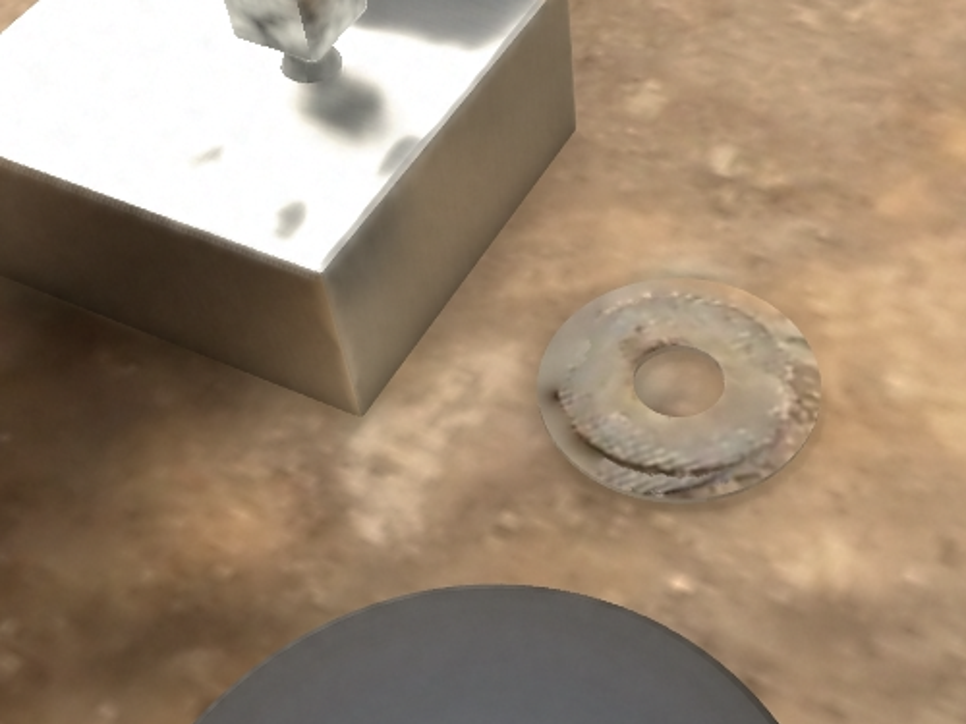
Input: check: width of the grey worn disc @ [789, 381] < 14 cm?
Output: Yep.
